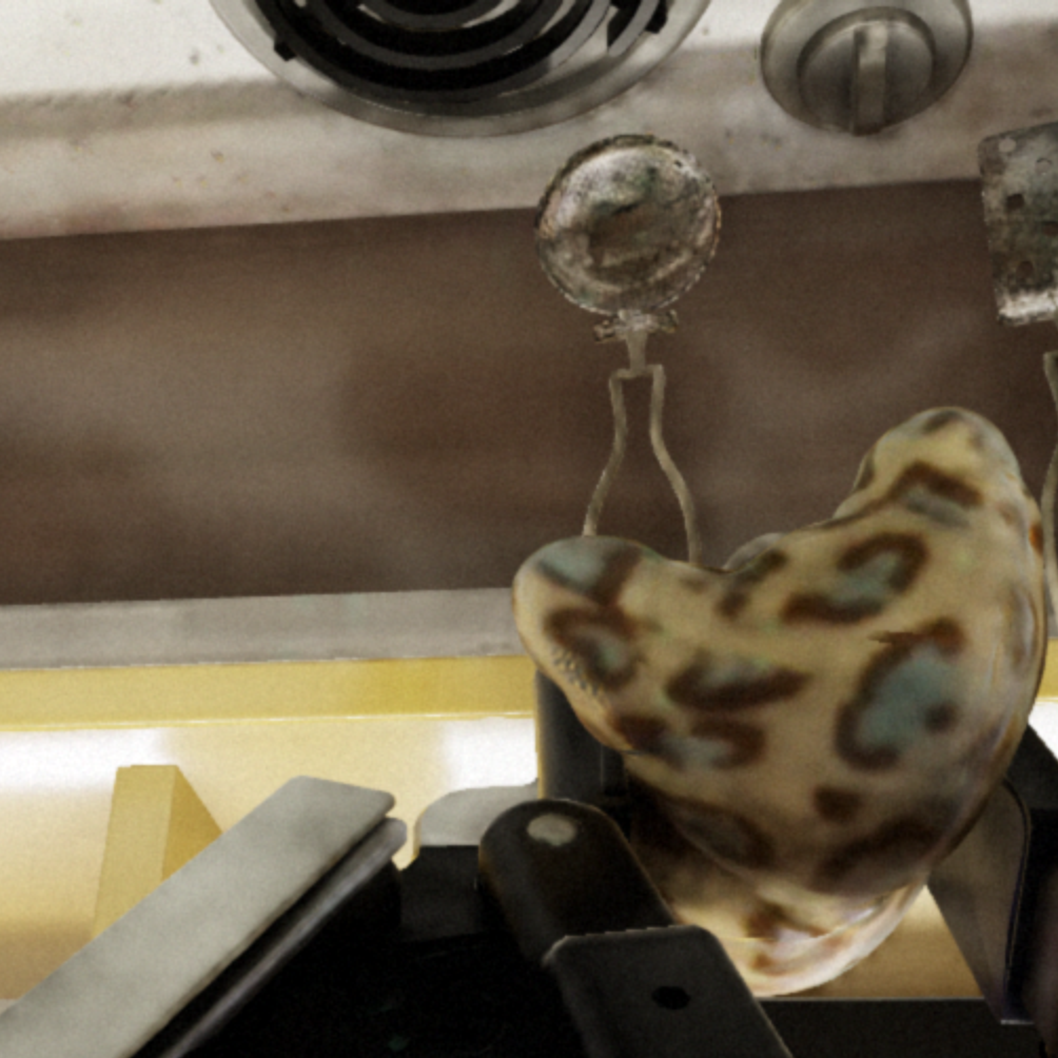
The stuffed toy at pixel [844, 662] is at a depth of 12.5 centimetres.
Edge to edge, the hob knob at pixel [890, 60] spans 3.5 centimetres.
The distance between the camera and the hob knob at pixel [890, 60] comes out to 39.5 centimetres.
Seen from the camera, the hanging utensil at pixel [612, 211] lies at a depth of 37.5 centimetres.
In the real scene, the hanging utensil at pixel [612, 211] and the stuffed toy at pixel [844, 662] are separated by 26.9 centimetres, point to point.
